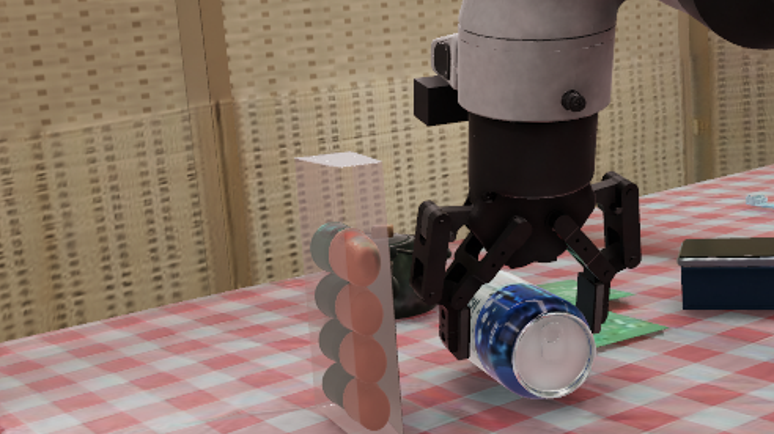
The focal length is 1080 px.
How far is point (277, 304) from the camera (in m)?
1.001
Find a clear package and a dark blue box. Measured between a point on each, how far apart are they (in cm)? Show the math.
Clear package: at (357, 326), depth ≈ 61.7 cm
Dark blue box: at (738, 285), depth ≈ 83.1 cm
Offset across the image ≈ 30.5 cm
Depth offset = 83.1 - 61.7 = 21.4 cm
Total distance = √(offset across the image² + depth offset²) = √(30.5² + 21.4²) = 37.3 cm
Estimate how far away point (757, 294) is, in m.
0.828
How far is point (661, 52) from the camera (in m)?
1.884
